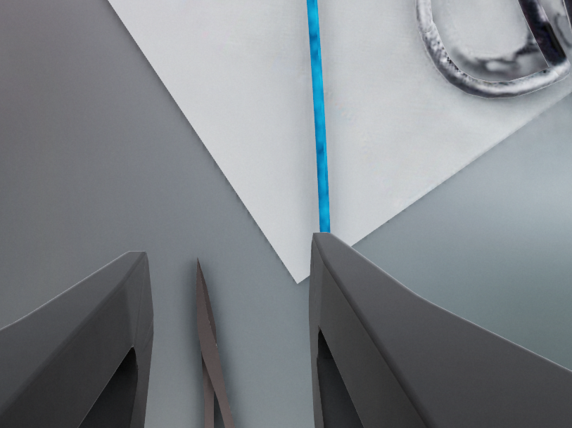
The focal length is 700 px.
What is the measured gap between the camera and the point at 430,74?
0.607ft

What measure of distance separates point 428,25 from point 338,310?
0.120m

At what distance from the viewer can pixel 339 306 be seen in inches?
2.81

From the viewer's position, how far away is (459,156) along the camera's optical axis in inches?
7.36

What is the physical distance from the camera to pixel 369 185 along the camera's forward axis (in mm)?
186

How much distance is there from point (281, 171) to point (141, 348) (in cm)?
9.6

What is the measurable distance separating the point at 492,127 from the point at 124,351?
13.3 cm

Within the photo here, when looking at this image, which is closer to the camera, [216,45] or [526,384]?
[526,384]

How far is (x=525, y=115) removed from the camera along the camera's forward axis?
7.38 inches

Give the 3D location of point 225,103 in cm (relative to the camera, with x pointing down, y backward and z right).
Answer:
(-2.9, -18.2, -1.6)

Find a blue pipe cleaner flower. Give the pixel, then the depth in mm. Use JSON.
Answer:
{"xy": [311, 9], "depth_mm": 173}

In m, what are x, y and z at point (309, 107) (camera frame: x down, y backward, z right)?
(-0.028, -0.183, 0.006)

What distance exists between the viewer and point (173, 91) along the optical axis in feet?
0.593

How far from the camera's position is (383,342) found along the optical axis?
5.4 centimetres

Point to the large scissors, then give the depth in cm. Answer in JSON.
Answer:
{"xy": [538, 28], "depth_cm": 17.4}

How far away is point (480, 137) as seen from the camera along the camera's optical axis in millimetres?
187

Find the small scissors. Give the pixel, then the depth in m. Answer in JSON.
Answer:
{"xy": [204, 319], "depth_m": 0.182}

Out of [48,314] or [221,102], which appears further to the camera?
[221,102]

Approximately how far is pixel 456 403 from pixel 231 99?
0.480 feet

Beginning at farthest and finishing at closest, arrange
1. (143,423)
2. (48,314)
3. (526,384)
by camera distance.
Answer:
(143,423)
(48,314)
(526,384)
